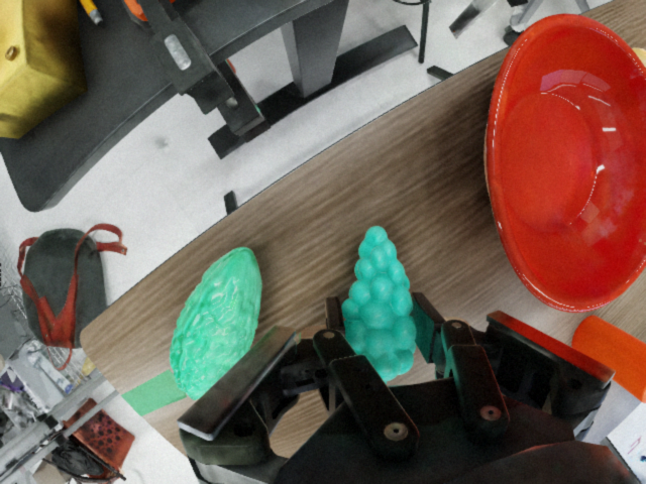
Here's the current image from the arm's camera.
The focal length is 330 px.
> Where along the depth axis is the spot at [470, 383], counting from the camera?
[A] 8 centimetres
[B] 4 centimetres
[A] 8 centimetres
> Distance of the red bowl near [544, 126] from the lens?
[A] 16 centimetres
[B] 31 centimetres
[A] 16 centimetres
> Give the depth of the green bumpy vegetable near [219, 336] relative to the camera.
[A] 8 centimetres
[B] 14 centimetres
[B] 14 centimetres
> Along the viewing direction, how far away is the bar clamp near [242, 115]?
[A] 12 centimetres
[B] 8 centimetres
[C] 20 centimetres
[C] 20 centimetres
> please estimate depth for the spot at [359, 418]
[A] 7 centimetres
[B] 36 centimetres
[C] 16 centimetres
[A] 7 centimetres
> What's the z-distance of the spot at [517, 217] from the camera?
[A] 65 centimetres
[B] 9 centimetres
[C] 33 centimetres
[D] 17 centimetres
[D] 17 centimetres
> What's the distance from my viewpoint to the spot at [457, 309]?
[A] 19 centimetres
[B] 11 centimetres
[A] 19 centimetres
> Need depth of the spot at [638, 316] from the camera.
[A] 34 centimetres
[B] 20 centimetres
[B] 20 centimetres
